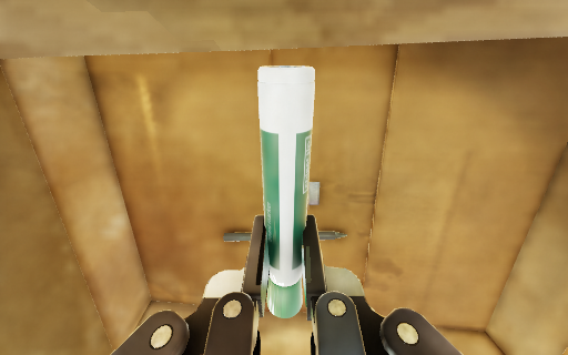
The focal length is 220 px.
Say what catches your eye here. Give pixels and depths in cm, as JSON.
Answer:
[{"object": "slender pointed rod", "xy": [232, 236], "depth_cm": 25.7}, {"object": "green marker", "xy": [285, 101], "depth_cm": 6.4}]

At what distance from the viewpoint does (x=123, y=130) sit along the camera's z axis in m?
0.231

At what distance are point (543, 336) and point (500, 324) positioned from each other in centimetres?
5.2

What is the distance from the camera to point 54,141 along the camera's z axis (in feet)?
0.598

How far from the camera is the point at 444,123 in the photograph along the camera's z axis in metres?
0.214

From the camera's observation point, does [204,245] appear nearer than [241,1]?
No

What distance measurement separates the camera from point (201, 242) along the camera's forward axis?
10.84 inches

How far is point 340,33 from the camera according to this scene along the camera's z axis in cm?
11.2

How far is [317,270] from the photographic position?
0.255ft

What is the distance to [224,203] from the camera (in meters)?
0.255

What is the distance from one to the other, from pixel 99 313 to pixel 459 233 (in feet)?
1.294

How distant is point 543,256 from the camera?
23.6 centimetres

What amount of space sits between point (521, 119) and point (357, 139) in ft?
0.492

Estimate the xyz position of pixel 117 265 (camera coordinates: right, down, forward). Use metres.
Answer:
(-0.186, 0.098, 0.250)

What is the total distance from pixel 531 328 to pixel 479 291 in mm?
50

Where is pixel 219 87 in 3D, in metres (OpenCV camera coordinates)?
(-0.061, -0.086, 0.212)

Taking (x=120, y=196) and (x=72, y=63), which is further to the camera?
(x=120, y=196)

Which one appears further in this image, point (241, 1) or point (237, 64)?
point (237, 64)
